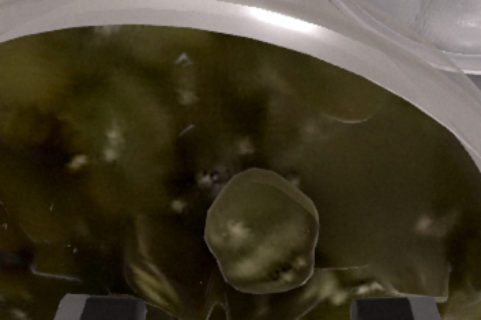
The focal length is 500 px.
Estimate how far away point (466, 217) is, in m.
0.107
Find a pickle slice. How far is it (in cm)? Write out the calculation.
Position in the image: (273, 236)
Opposite edges: (205, 224), (317, 239)
Apparent span = √((317 − 205)² + (239 − 224)²) = 113 px
True span ≈ 2.2 cm
Distance = focal length × true span / apparent span = 500 × 2.2 / 113 = 9.7 cm
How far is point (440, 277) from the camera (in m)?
0.106
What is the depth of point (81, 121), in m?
0.093
